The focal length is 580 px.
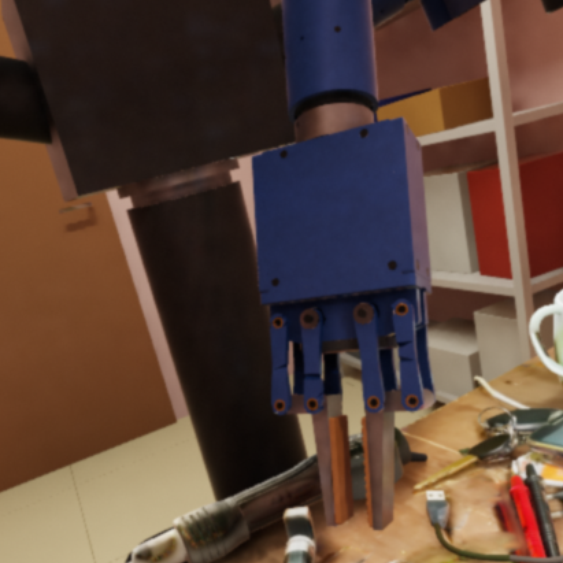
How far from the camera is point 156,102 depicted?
26.90 inches

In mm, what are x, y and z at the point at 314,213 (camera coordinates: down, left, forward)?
(-32, -15, 296)

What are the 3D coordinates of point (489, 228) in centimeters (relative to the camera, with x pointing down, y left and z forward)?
(-13.5, -56.5, 163.0)

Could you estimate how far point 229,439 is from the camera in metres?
0.78

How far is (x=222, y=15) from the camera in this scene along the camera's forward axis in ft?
2.33

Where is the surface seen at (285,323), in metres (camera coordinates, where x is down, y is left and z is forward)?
(0.024, -0.001, 0.300)

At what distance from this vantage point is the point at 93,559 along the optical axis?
1626 millimetres

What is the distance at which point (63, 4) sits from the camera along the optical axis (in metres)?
0.63

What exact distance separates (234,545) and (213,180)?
48.7 cm

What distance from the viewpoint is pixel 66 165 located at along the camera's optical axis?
661mm

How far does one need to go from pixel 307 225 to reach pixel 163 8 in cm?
49.4

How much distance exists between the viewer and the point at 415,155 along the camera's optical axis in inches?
11.88

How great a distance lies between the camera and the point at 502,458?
40.6 cm

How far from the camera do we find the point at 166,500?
1869 mm

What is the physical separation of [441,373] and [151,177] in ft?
4.93
